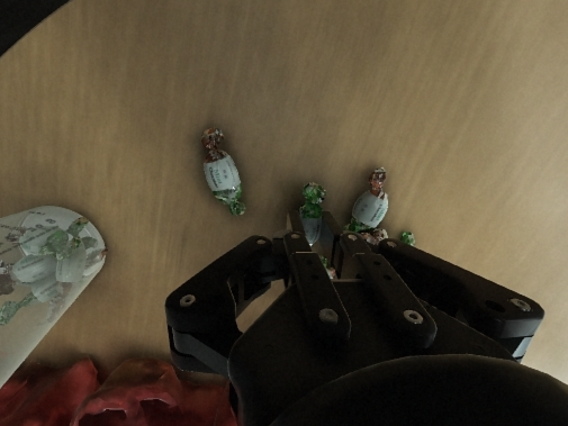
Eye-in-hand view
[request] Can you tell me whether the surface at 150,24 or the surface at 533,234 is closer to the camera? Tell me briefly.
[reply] It's the surface at 150,24.
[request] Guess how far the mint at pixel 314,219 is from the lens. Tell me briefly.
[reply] Close to 16.5 cm.
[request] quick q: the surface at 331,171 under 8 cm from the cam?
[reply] No.
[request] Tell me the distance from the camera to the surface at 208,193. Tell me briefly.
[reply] I'd say 16.9 cm.
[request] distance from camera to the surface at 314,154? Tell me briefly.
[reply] The surface at 314,154 sits about 16.5 cm away.
